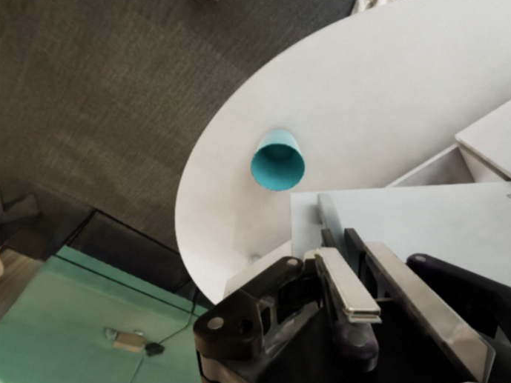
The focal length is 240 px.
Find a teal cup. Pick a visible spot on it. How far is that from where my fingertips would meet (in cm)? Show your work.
Where the fingertips would meet: pixel (337, 241), depth ≈ 17.1 cm
Teal cup: pixel (280, 163), depth ≈ 42.7 cm
Ahead = object depth − fingertip depth = 42.7 − 17.1 = 25.6 cm
Right of the fingertips ≈ -4.8 cm
Down from the fingertips ≈ -9.6 cm
Straight-line distance = √(ahead² + right² + down²) = √(25.6² + (-4.8)² + (-9.6)²) = 27.8 cm
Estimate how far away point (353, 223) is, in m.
0.223
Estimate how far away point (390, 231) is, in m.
0.212
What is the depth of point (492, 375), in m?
0.064
